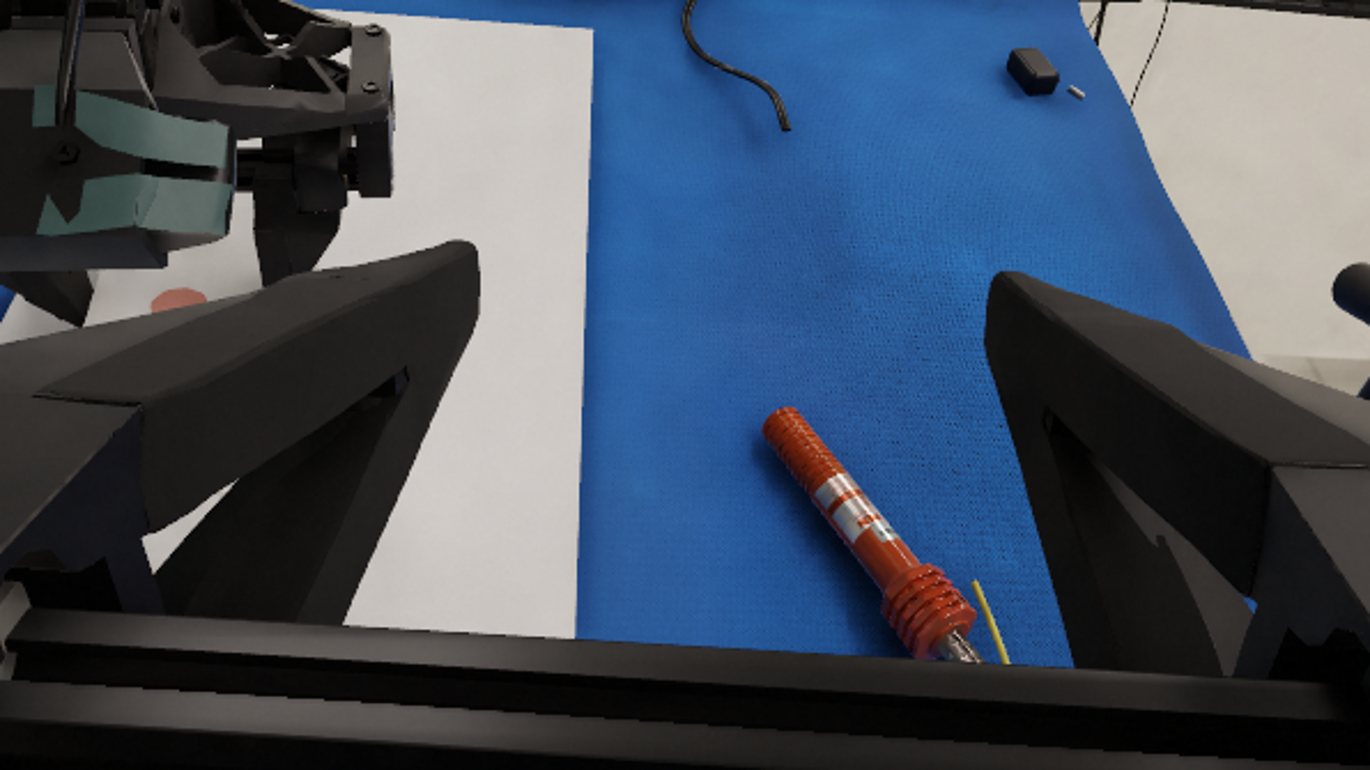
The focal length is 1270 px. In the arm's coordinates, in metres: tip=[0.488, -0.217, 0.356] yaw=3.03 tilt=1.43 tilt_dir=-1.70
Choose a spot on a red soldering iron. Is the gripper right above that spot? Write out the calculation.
Red soldering iron: pixel (945, 614)
Going straight down, the gripper lands: below the image
Offset right in the image ~ 0.097 m
Offset up in the image ~ 0.127 m
Image right, in the arm's axes = (cos(yaw), sin(yaw)) = (cos(3.03), sin(3.03)) = (-0.994, 0.111)
Image up, in the arm's axes = (-sin(yaw), cos(yaw)) = (-0.111, -0.994)
Move = offset right * image right + offset up * image up = 0.097 * (-0.994, 0.111) + 0.127 * (-0.111, -0.994) = (-0.111, -0.115) m
Target = tip + move = (0.488, -0.217) + (-0.111, -0.115) = (0.377, -0.332) m
Length of the move = sqrt((-0.111)**2 + (-0.115)**2) = 0.160 m
Lined up (within 0.02 m)? 0.160 >= 0.02, so no
